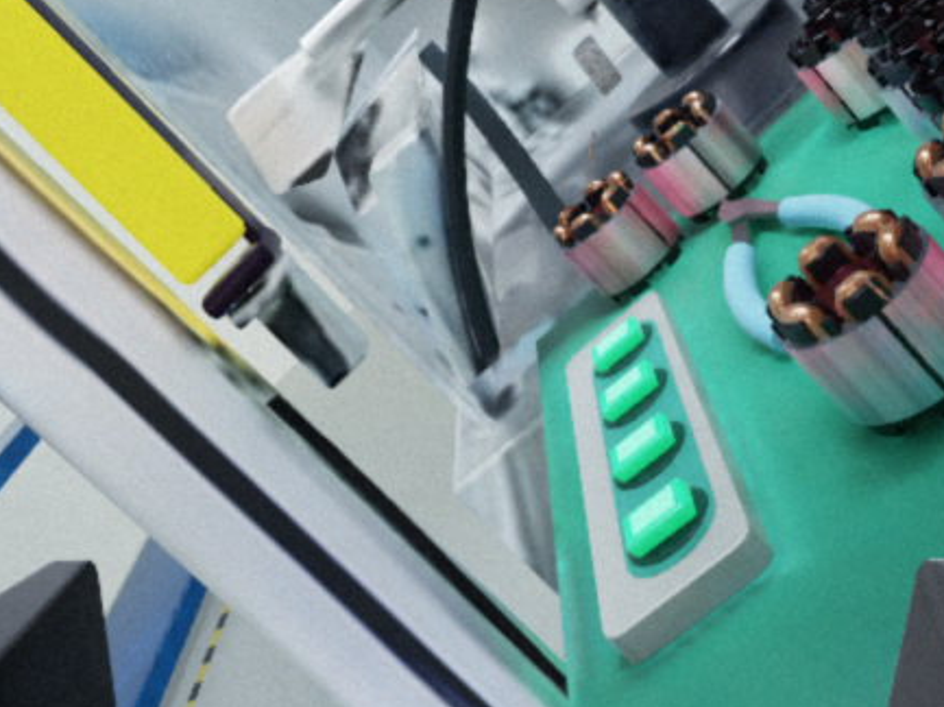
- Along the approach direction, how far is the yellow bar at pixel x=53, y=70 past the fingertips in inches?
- 12.1 inches
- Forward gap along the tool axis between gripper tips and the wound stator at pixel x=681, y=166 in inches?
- 13.5 inches
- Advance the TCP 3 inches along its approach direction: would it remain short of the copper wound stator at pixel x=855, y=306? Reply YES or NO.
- YES
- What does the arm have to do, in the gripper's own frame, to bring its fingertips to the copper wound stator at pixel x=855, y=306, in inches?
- Right: 3.2 inches, down: 2.0 inches, forward: 6.1 inches
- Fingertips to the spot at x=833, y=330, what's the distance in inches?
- 7.2 inches
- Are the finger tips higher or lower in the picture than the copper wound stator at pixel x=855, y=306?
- Lower
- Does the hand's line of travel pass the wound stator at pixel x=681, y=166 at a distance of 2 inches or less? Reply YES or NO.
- NO
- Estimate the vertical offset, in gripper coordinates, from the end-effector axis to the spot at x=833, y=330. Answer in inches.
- Down: 2.2 inches
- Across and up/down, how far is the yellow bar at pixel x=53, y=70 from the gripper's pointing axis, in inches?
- Left: 4.6 inches, down: 1.7 inches
